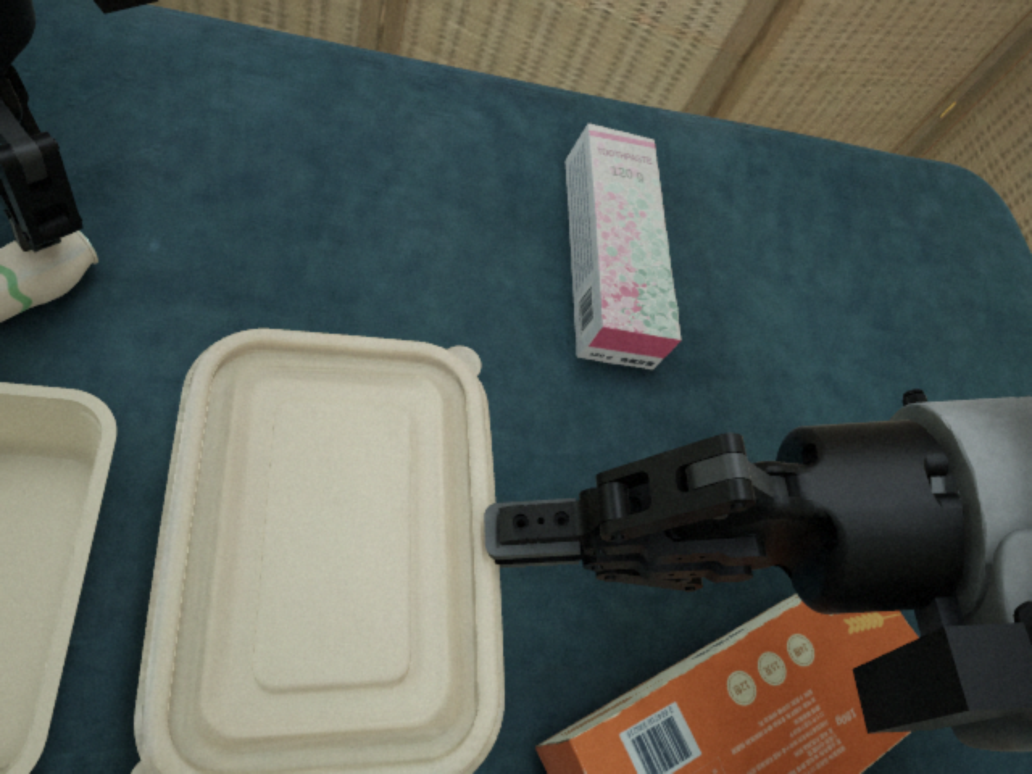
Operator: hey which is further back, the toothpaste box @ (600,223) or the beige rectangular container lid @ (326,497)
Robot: toothpaste box
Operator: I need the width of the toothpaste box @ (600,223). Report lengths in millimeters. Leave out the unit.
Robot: 71
